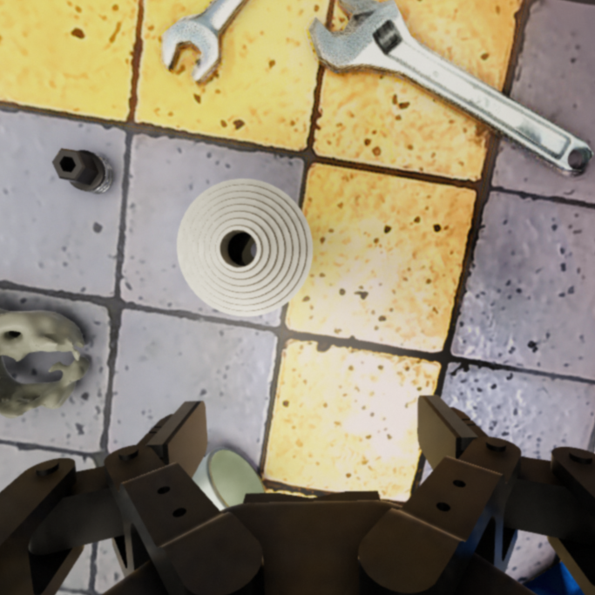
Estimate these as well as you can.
Question: How distant is the black hex fitting seen at [85, 172] from the silver disc seen at [205, 253]?
Answer: 17.1 cm

Question: How distant is the silver adjustable wrench seen at [373, 38] from the spot at pixel [11, 159]?
Answer: 32.1 cm

Question: How distant is the spot at pixel [236, 355] from the spot at pixel [374, 43]?
Answer: 28.5 cm

Question: How distant is the spot at pixel [260, 122] from the spot at pixel [20, 409]?
Answer: 30.8 cm

Question: How distant is the spot at pixel [448, 209] from the spot at pixel [12, 516]?
Answer: 32.7 cm

Question: How far from the camera would you say the silver disc seen at [205, 253] is?
Answer: 18.6 cm

Question: what depth is the silver adjustable wrench seen at [373, 38] at
Answer: 28.3 cm

